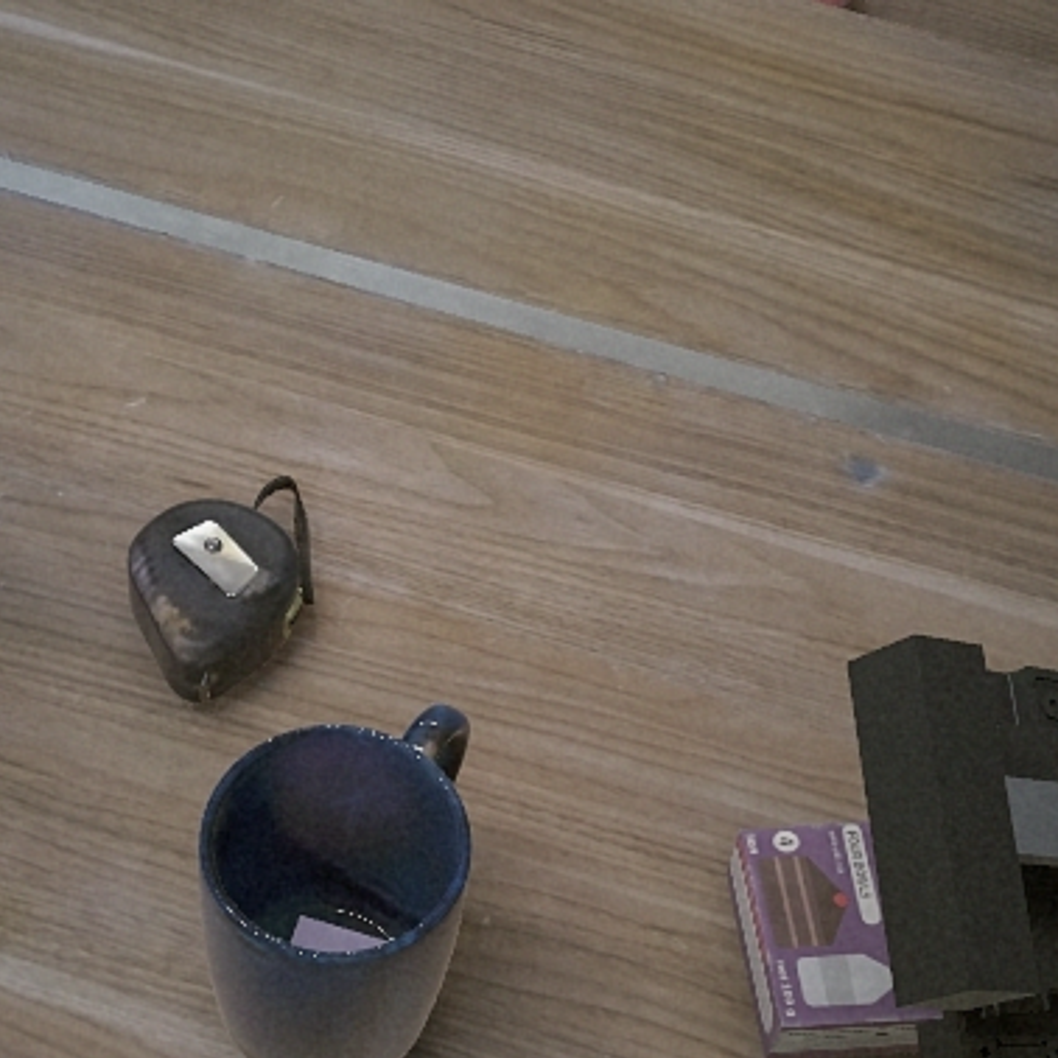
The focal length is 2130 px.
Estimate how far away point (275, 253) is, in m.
0.932
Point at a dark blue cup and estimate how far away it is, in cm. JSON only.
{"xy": [320, 849], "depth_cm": 71.2}
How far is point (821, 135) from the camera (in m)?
1.013
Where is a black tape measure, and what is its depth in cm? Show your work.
Pixel: (191, 619)
Endpoints: (202, 498), (249, 676)
Apparent size = √((249 - 202)² + (676 - 498)²) = 184 px
Physical size ≈ 7.0 cm
Distance from the camera = focal length × physical size / apparent size = 2130 × 7.0 / 184 = 81.0 cm
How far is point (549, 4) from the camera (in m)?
1.055
